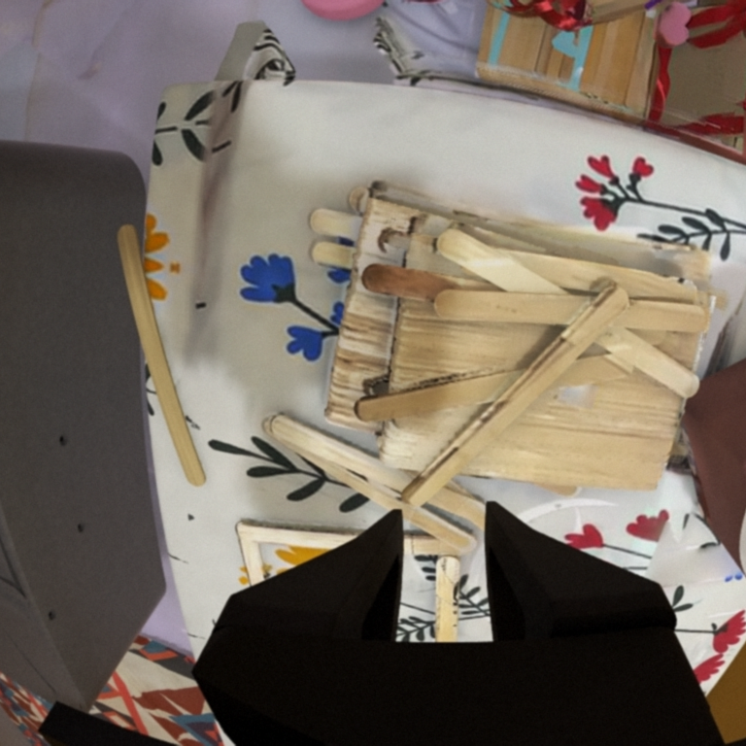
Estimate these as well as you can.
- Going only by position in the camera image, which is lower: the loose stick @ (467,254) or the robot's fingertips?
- the robot's fingertips
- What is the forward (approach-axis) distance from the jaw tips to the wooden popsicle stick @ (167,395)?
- 8.0 centimeters
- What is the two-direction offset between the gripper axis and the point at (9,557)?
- left: 30.4 centimeters; down: 10.5 centimeters
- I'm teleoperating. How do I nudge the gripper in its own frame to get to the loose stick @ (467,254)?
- right: 0.8 centimeters; up: 7.4 centimeters; forward: 4.8 centimeters
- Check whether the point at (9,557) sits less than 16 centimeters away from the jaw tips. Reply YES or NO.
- NO
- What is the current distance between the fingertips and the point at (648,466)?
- 10.1 centimeters
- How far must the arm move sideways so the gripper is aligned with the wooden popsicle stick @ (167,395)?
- left: 13.7 centimeters
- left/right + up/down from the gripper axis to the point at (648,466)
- right: 8.7 centimeters; down: 1.1 centimeters
